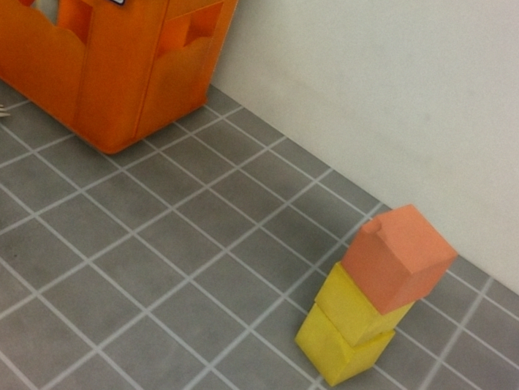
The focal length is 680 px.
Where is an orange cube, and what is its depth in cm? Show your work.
Position in the image: (377, 260)
Edge pixels: (361, 290), (432, 226)
Apparent size = sqrt((432 - 361)^2 + (290 - 226)^2) = 96 px
True size: about 4.9 cm
Distance = focal length * true size / apparent size = 680 * 4.9 / 96 = 34.7 cm
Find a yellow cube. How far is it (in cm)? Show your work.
Position in the image: (350, 309)
Edge pixels: (321, 288), (391, 329)
Apparent size = sqrt((391 - 321)^2 + (329 - 288)^2) = 81 px
True size: about 4.6 cm
Distance = focal length * true size / apparent size = 680 * 4.6 / 81 = 38.6 cm
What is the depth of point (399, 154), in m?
0.51
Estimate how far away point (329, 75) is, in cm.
52.2
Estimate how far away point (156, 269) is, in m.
0.41
